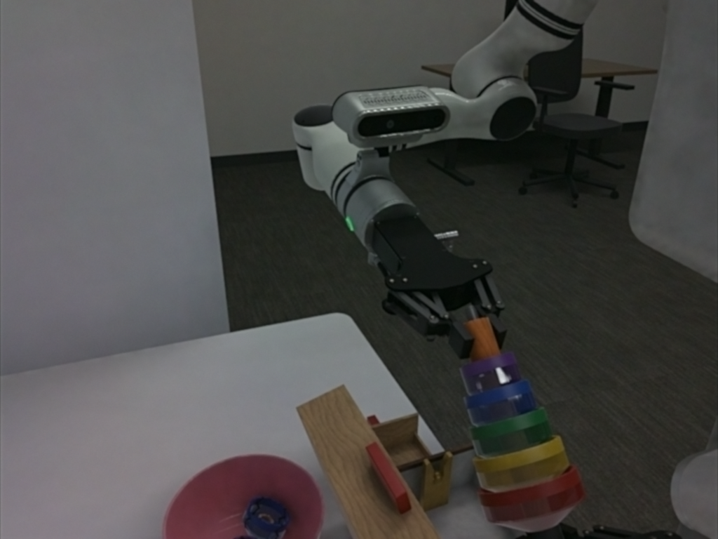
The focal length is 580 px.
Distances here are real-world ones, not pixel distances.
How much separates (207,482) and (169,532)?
66 millimetres

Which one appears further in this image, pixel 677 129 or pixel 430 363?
pixel 430 363

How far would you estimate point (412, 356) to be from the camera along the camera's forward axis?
2.190 meters

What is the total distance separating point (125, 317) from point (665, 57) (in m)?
0.811

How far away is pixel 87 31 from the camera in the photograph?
2.437 ft

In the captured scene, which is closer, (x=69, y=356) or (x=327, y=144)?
(x=327, y=144)

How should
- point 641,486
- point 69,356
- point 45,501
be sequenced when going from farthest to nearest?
1. point 641,486
2. point 69,356
3. point 45,501

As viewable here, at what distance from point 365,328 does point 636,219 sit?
6.247ft

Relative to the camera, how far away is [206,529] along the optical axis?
585 mm

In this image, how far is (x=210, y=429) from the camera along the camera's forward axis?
75.8 centimetres

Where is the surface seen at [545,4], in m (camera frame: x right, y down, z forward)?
(0.183, -0.260, 0.565)

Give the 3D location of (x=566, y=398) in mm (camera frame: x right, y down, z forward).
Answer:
(708, 442, 1965)

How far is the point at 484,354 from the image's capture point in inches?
15.29

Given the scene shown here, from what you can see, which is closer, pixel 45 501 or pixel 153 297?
pixel 45 501

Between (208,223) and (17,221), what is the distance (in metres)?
0.261

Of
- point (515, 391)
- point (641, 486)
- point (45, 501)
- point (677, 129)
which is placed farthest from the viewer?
point (641, 486)

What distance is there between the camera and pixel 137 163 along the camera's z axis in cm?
83.4

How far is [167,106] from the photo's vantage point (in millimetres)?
818

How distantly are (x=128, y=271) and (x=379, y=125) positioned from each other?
57.7 cm

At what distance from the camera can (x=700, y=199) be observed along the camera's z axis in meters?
0.432

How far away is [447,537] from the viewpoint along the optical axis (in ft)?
1.592

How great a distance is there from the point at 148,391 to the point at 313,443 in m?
0.518

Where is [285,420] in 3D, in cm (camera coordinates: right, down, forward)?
(-9.9, 20.3, 77.4)
